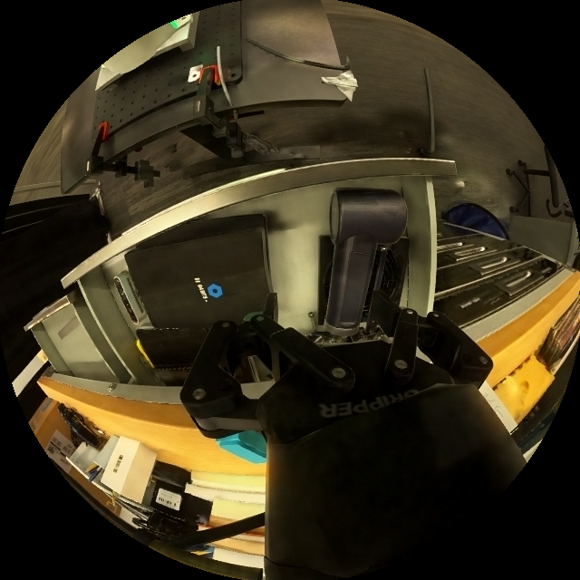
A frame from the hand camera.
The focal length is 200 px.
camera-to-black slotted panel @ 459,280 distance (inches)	12.0
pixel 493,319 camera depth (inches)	7.7
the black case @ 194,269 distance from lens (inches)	8.6
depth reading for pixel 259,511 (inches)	7.8
